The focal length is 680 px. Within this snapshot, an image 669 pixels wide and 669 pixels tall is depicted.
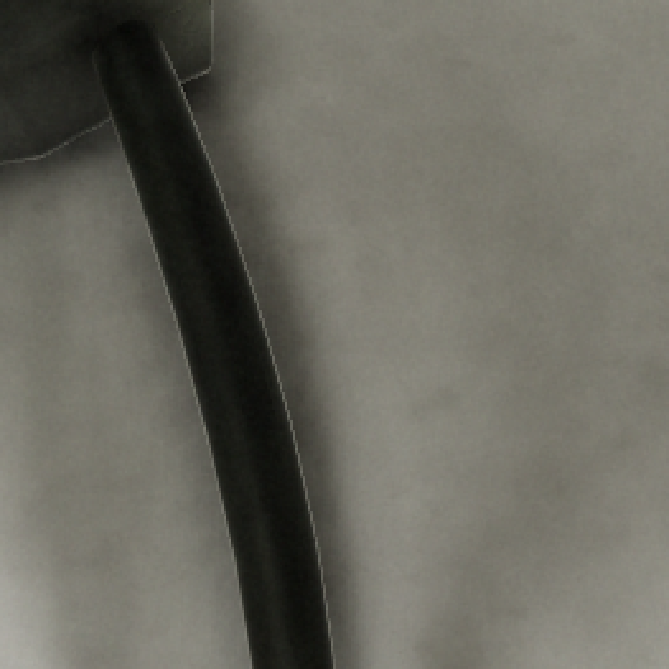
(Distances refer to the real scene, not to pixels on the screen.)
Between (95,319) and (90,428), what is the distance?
0.014 metres

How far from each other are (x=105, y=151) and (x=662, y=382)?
82 millimetres

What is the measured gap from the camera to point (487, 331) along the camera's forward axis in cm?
8.7

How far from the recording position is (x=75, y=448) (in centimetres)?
7.6

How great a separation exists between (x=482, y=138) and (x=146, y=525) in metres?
0.069

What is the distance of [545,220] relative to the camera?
0.301 ft

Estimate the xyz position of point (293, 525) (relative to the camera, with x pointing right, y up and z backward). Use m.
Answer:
(-0.004, -0.017, -0.059)

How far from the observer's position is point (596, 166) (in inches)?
3.76

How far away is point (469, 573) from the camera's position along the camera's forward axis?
0.259ft

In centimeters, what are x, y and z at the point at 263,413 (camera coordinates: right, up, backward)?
(-0.6, -0.7, -6.0)

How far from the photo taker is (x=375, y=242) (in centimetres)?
8.7

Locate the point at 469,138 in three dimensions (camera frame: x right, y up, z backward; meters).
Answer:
(0.019, 0.028, -0.093)

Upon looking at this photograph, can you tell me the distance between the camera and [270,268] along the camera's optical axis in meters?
0.084

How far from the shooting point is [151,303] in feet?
0.266

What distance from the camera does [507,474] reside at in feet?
0.271
